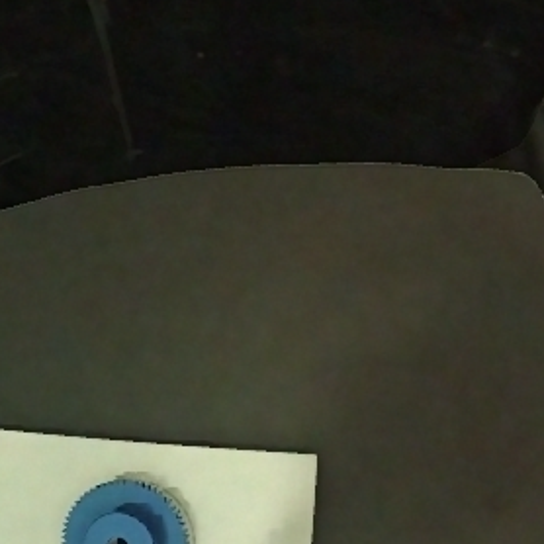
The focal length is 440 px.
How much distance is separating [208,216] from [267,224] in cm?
3.5

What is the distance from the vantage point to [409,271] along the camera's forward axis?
0.264m

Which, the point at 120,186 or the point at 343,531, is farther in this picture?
the point at 120,186

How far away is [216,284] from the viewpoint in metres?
0.242

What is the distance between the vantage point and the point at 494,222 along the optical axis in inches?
11.45

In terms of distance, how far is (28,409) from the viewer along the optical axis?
19.8 cm

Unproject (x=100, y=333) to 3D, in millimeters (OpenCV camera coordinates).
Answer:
(-92, 30, 222)

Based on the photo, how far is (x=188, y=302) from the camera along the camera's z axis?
0.774 feet

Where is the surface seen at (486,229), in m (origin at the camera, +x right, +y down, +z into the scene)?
(0.150, -0.039, 0.287)

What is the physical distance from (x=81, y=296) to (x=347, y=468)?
174mm

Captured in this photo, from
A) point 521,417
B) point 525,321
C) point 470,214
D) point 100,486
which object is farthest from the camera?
point 470,214

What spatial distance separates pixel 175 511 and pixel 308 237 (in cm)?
17.0

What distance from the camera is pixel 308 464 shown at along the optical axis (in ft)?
0.645

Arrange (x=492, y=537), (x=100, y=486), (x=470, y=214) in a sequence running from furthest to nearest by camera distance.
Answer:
1. (x=470, y=214)
2. (x=492, y=537)
3. (x=100, y=486)

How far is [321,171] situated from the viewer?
28.8 centimetres

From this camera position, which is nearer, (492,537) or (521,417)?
(492,537)

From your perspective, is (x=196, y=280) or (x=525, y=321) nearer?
(x=196, y=280)

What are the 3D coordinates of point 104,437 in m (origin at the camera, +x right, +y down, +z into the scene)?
(-0.085, 0.081, 0.197)

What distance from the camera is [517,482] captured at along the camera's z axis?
21.3 centimetres

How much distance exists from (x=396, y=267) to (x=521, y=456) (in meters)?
0.140

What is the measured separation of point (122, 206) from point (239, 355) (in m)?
0.117

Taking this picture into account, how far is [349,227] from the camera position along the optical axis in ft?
0.882

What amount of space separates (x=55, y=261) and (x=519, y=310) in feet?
0.968
